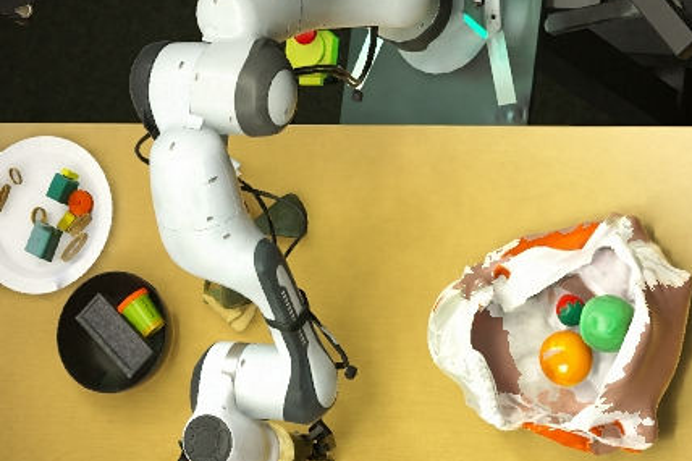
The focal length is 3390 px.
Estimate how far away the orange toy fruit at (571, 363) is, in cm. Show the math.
Real size ~ 7.3 cm
Endpoints: (546, 338), (586, 378)
Size in the image = sqrt((586 - 546)**2 + (378 - 338)**2) = 57 px
Distance from the camera = focal length * real size / size in the image = 3390 * 7.3 / 57 = 434.2 cm
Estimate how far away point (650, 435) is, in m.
4.371
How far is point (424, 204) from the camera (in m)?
4.620
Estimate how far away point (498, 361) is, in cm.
451.1
